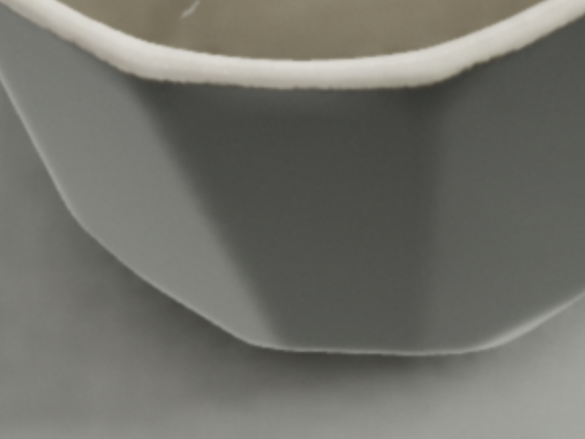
Kindly provide the distance between the spot at pixel (224, 86) and the spot at pixel (5, 269). Report lengths in centimeters. Answer: 12
In three-dimensional space, how far apart are the spot at pixel (380, 68) and the spot at pixel (565, 86) (centimeters)? Answer: 2
What's the camera's distance to the spot at pixel (565, 86) (centimeters)? Answer: 28
